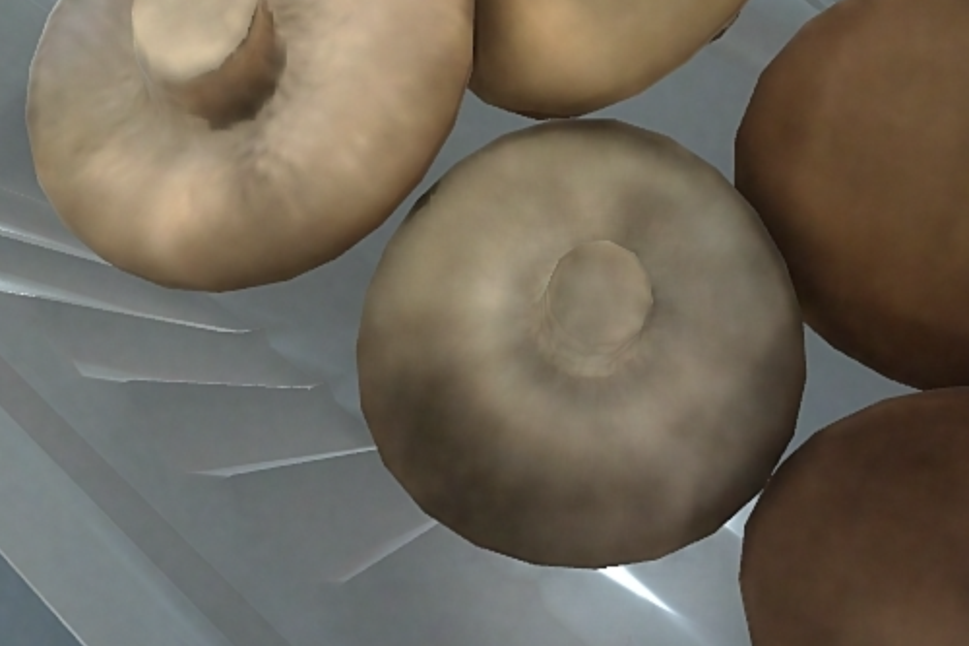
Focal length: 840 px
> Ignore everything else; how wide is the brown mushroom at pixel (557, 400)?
0.042 m
